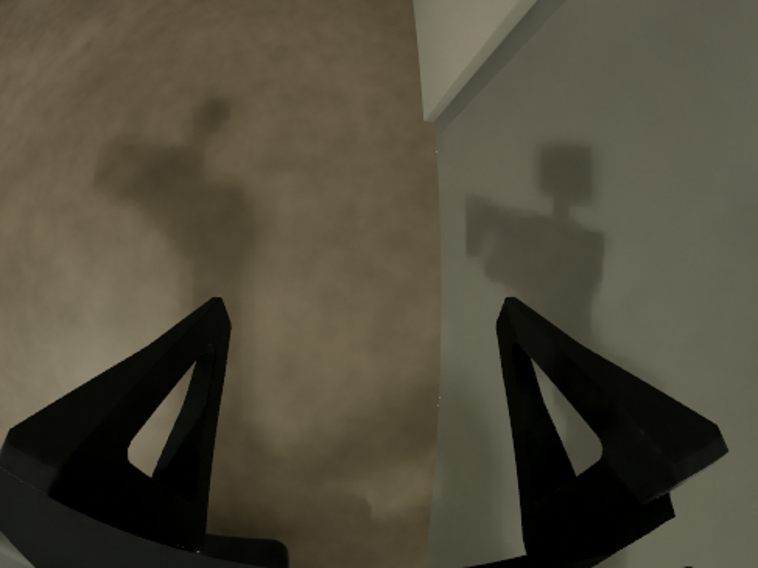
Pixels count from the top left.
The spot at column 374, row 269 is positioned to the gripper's right.
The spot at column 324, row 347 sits 38 cm from the gripper's fingertips.
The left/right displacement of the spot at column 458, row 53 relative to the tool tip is 13 cm to the right.
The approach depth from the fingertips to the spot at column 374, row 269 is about 31 cm.
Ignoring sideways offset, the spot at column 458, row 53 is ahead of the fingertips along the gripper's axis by 41 cm.
